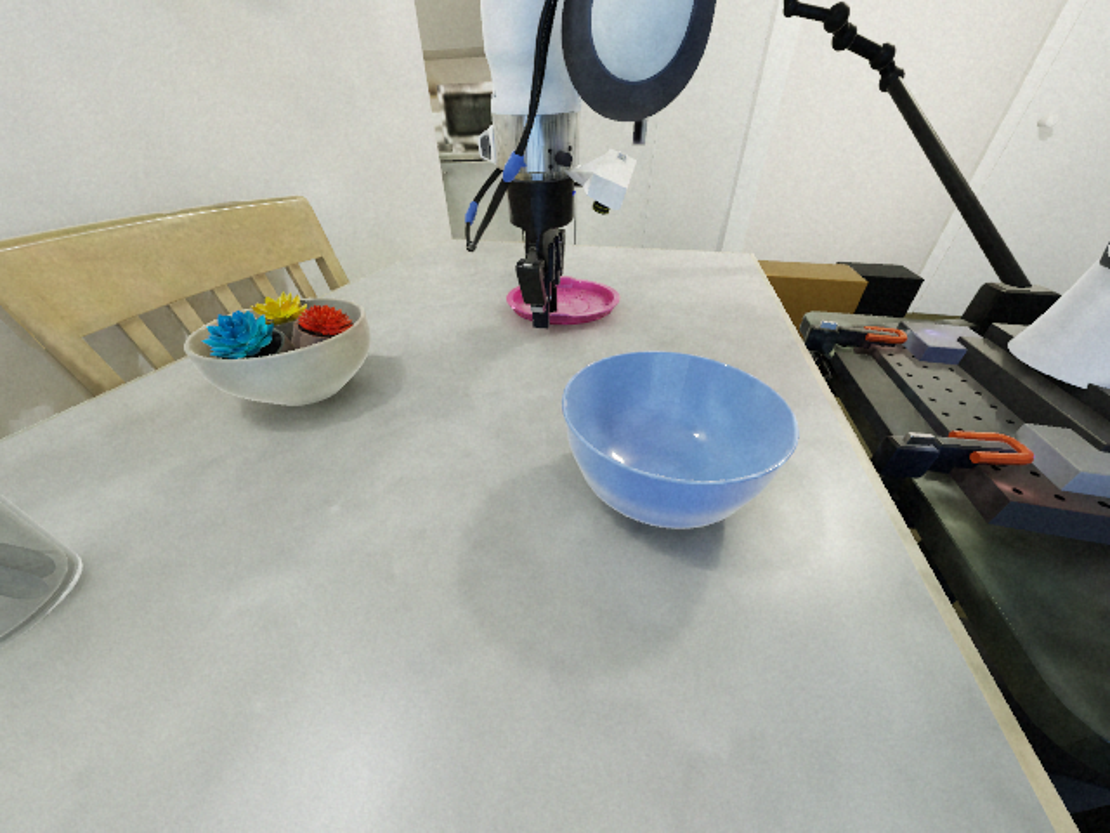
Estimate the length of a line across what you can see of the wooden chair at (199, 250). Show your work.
Physical size ≈ 41.1 cm
Edges: (15, 333), (308, 202)
Size in pixels = √((308 − 15)² + (333 − 202)²) = 321 px
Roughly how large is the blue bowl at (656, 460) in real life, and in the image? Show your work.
Physical size ≈ 13.7 cm
Edges: (568, 439), (797, 439)
Size in pixels = 797 − 568 = 229 px
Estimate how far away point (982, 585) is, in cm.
25.2
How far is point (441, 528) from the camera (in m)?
0.265
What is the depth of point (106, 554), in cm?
25.2
